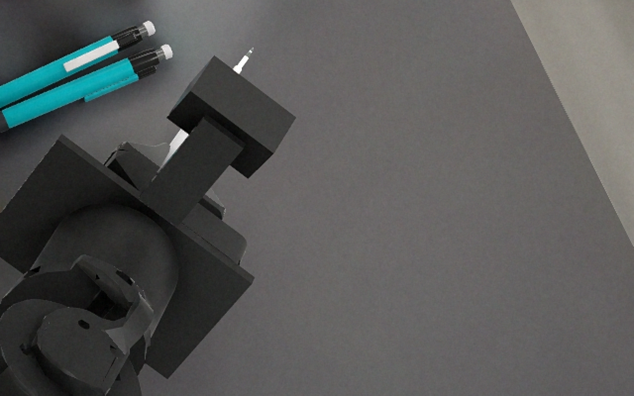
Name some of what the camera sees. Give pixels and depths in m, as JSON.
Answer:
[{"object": "teal writing instrument", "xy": [19, 91], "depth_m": 0.984}]

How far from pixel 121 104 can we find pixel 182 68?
36 millimetres

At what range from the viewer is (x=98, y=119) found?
39.09 inches

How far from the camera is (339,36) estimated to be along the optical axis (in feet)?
3.330

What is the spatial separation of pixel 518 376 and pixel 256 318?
0.429ft

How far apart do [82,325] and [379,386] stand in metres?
0.251

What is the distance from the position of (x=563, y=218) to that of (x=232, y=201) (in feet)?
0.542

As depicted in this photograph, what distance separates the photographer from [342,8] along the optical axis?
102.0 cm

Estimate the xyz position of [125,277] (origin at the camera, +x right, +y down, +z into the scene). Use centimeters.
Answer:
(-7.5, 3.1, 78.1)

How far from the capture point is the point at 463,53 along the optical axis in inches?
40.01

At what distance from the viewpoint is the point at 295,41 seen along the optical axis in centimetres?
101.3

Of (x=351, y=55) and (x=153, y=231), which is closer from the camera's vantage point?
(x=153, y=231)

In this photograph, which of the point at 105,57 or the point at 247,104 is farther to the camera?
the point at 105,57

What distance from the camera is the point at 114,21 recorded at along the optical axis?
101.0cm

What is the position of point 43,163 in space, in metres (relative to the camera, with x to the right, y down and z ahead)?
(-0.115, -0.014, 0.836)

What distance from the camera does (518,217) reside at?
991 mm

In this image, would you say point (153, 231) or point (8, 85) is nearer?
point (153, 231)

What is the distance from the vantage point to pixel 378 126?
1.001 m
